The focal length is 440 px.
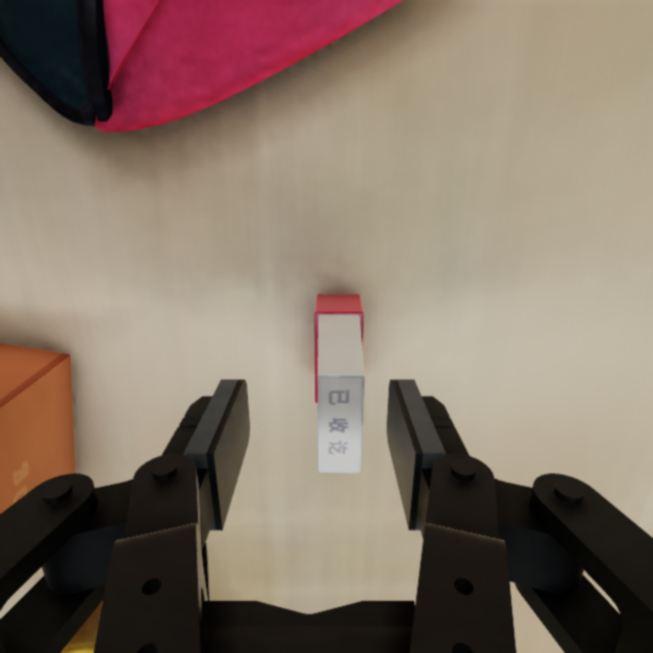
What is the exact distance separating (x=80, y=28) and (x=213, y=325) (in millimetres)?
105

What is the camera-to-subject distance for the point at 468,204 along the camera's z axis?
0.162 meters

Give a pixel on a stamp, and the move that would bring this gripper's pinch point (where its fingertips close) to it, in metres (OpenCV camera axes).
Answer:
(339,451), offset (0.006, 0.010, -0.003)

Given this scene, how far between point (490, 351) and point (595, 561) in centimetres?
12.1

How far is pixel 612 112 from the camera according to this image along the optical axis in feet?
0.494

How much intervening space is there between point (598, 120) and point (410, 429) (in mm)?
131

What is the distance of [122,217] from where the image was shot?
0.545 feet

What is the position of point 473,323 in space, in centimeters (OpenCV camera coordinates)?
(6.1, -0.1, 18.0)

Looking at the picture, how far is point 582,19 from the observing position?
141mm

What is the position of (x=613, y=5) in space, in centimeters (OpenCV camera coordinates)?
(9.2, -10.3, 13.9)

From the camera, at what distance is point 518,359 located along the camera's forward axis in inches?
7.31

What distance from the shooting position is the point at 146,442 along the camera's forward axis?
0.669 feet

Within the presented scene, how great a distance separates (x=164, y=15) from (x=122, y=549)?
0.133 metres

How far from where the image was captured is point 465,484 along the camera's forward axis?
0.277ft

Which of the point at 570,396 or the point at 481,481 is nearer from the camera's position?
the point at 481,481

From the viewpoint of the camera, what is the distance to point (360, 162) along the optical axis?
158 mm

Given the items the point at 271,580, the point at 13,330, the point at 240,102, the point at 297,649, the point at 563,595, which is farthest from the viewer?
the point at 271,580

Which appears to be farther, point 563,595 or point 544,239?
point 544,239
